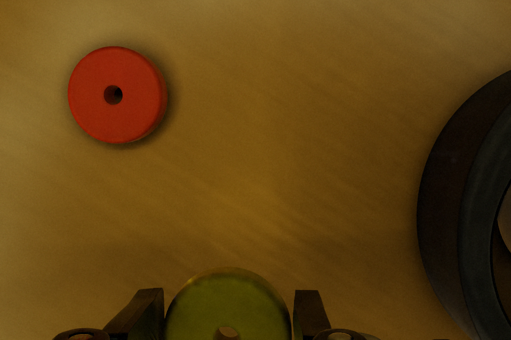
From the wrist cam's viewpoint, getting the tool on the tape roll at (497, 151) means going up.
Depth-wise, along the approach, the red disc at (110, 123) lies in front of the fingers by 1.8 inches.
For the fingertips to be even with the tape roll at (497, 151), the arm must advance 0.2 inches.
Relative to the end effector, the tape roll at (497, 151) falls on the right.
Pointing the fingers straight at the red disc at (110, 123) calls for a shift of 1.9 inches left and 2.3 inches up.
